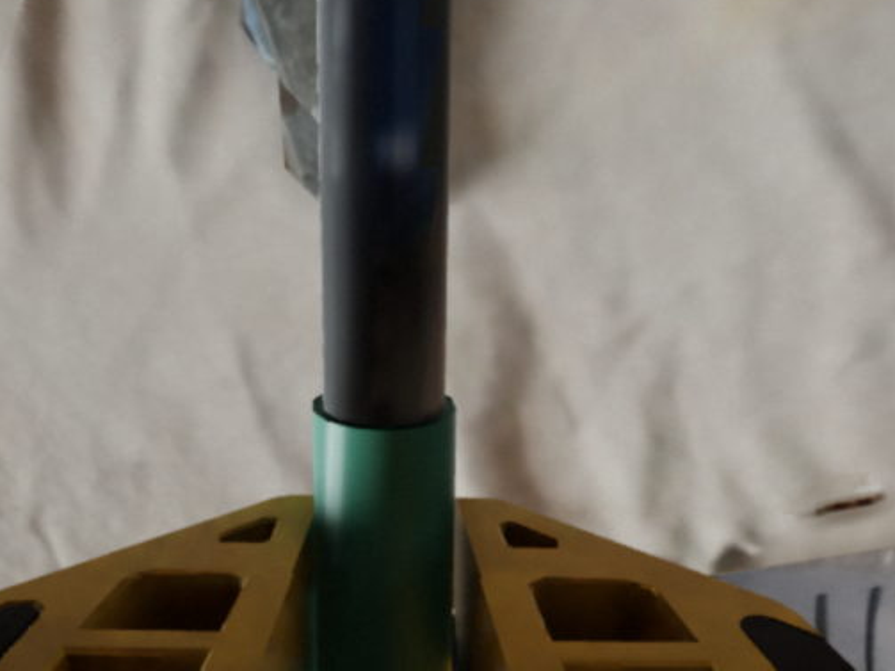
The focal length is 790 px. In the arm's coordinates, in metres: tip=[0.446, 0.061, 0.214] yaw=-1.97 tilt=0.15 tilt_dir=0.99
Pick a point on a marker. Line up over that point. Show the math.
Marker: at (365, 6)
Spot straight below the gripper: (471, 160)
Error right in the picture ≈ -0.002 m
Error up in the picture ≈ 0.058 m
Picture right, in the arm's axes = (cos(yaw), sin(yaw)) = (cos(-1.97), sin(-1.97)) = (-0.389, -0.921)
Picture up, in the arm's axes = (-sin(yaw), cos(yaw)) = (0.921, -0.389)
Move = error right × picture right + error up × picture up = -0.002 × (-0.389, -0.921) + 0.058 × (0.921, -0.389) = (0.054, -0.021) m
Goal = tip + move = (0.446, 0.061) + (0.054, -0.021) = (0.500, 0.040) m
Distance to move = √(0.054² + (-0.021)²) = 0.058 m
Lined up already (within 0.02 m)? 0.058 ≥ 0.02, so no
